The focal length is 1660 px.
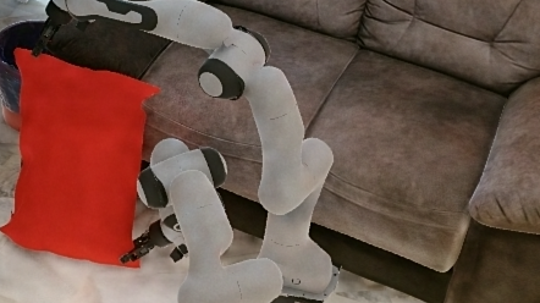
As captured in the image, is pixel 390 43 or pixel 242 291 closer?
pixel 242 291

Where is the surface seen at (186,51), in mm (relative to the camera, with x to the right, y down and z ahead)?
(-231, -275, 4573)

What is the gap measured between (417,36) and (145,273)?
1005 millimetres

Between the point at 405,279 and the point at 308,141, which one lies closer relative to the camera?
the point at 308,141

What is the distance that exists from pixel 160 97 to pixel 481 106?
2.890ft

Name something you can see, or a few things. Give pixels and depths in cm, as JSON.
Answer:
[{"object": "red pillow", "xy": [87, 213], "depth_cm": 445.9}]

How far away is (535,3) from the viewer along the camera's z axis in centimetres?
452.2

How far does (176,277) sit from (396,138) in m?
0.728

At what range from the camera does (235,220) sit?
15.172 ft

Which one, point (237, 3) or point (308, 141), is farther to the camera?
point (237, 3)

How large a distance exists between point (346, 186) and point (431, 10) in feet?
1.995

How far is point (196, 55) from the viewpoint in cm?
455.9

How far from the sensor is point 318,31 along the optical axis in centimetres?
473.6

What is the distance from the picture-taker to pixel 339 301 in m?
4.574

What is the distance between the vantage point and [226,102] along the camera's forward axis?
445.0cm

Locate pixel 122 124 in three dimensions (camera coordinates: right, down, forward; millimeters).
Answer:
(-388, -72, 4361)

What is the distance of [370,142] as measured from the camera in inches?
172.54

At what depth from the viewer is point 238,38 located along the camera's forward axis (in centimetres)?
402.8
